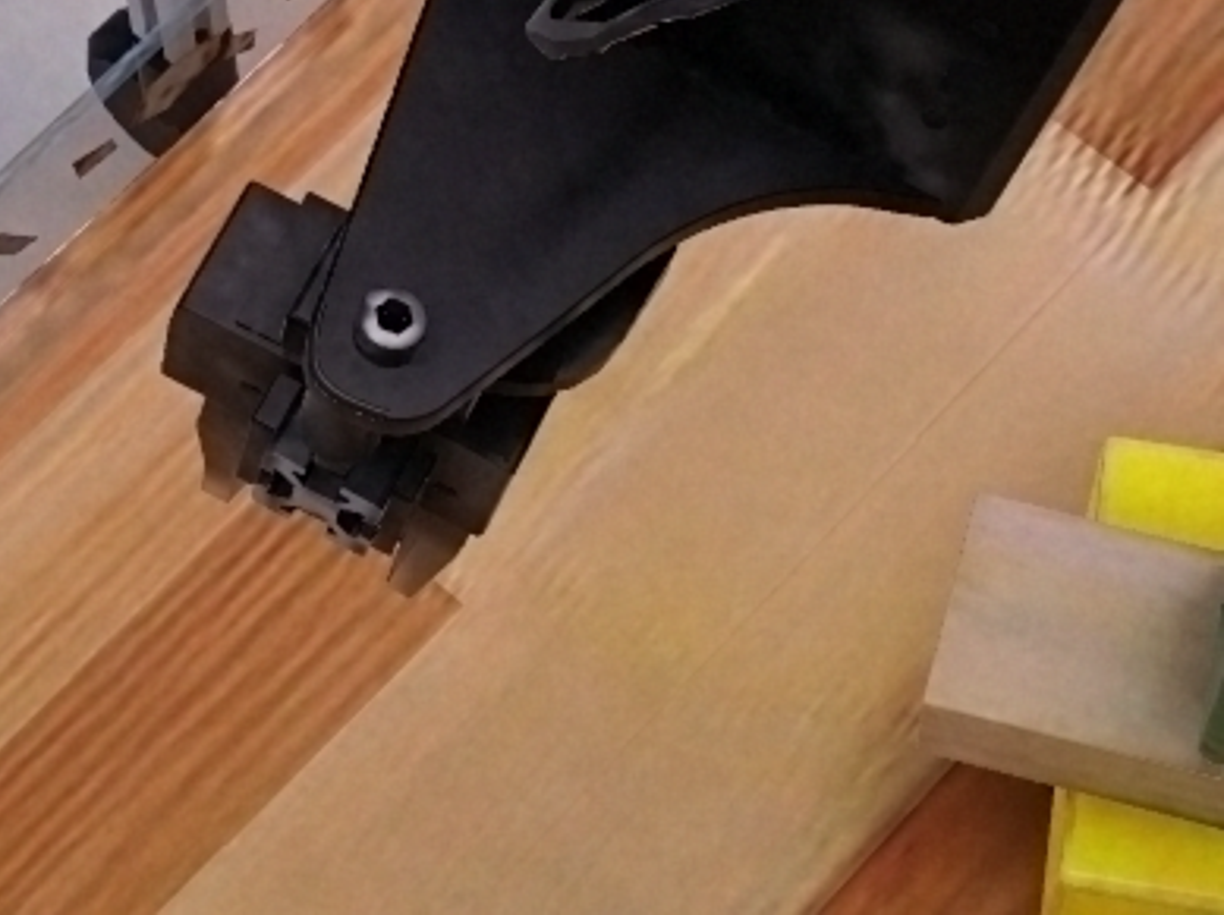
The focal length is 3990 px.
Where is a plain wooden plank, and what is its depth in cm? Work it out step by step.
Location: (1080, 668)
Opposite edges: (1066, 788), (1131, 528)
Span in the image = sqrt((1131 - 1066)**2 + (788 - 528)**2) = 268 px
Physical span ~ 3.2 cm
Depth = focal length * physical span / span in the image = 3990 * 3.2 / 268 = 47.6 cm
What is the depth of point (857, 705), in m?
0.512
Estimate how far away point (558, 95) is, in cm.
29.7
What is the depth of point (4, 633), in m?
0.526
